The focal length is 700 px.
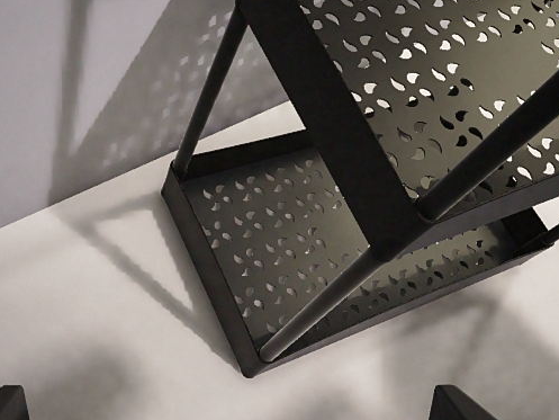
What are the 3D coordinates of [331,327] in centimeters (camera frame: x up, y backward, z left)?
(-10.3, -62.1, -4.5)

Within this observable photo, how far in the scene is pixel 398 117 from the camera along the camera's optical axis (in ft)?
1.386

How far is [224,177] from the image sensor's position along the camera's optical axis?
25.83 inches

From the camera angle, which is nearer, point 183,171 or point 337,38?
point 337,38

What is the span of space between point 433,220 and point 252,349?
25.0 cm

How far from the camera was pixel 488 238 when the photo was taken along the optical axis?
72.9 cm

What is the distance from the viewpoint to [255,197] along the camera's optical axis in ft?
2.157

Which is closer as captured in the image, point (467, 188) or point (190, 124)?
point (467, 188)

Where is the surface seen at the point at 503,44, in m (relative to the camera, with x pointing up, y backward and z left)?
(0.112, -0.487, -0.152)

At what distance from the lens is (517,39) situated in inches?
19.45

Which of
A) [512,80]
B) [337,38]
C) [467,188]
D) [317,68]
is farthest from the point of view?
[512,80]

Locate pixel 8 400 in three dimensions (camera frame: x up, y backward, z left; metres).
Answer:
(-0.027, -0.098, 0.039)

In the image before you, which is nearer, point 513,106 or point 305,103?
point 305,103

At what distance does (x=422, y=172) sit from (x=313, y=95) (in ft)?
0.261

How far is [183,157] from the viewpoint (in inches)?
22.44

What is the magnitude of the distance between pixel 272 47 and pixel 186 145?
17.2 centimetres

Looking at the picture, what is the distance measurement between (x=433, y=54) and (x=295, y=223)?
245 mm

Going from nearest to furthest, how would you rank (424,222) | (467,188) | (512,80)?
(467,188)
(424,222)
(512,80)

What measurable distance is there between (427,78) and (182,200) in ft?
0.781

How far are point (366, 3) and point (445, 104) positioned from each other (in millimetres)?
85

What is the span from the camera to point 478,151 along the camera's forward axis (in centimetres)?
29.5

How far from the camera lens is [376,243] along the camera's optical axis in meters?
0.371

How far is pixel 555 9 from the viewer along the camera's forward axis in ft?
1.721
